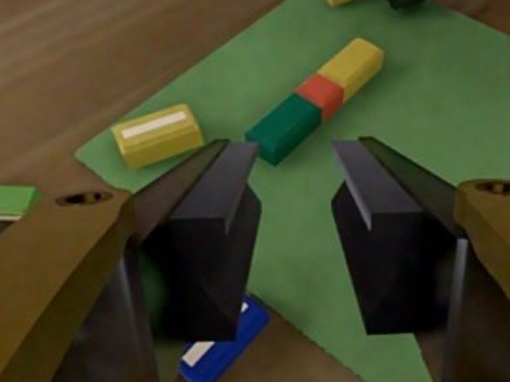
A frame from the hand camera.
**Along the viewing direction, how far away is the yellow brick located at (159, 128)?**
7 inches

